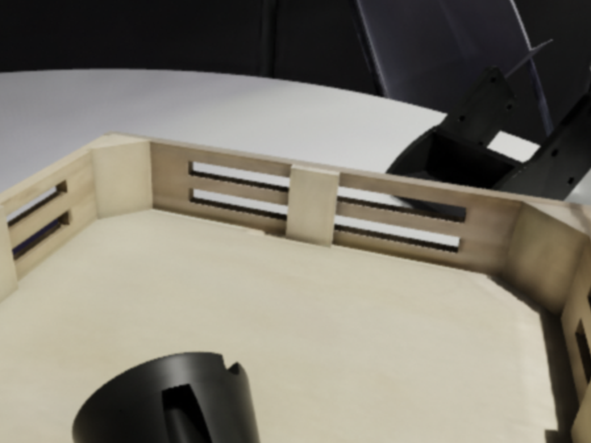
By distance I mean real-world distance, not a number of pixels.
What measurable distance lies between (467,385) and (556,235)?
99 millimetres

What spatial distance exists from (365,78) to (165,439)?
58.16 inches

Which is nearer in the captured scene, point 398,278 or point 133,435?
point 133,435

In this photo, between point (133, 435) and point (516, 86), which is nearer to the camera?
point (133, 435)

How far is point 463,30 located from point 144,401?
0.915 metres

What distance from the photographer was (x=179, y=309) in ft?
0.986

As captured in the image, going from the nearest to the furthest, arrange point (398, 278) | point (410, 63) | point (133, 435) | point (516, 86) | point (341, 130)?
point (133, 435)
point (398, 278)
point (341, 130)
point (410, 63)
point (516, 86)

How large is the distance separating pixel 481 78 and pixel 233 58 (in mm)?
872

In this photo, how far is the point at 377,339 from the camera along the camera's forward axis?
0.961 feet

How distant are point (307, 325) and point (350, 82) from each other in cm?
130.2

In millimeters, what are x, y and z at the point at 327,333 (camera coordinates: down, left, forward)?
(56, -15, 294)

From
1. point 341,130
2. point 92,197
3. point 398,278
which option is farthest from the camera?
point 341,130

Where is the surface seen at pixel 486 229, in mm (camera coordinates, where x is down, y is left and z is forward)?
(4, -108, 343)

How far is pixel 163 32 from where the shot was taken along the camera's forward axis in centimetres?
113.6

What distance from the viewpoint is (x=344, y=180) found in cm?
35.2

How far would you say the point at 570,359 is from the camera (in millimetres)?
291

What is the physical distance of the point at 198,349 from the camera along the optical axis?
0.275 meters

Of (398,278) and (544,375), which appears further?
(398,278)

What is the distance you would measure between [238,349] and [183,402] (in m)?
0.098

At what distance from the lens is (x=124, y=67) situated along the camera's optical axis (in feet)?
3.668

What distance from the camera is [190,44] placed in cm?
118.1

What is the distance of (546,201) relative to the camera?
1.088 feet

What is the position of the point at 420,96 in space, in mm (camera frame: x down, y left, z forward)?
(-172, -170, 813)
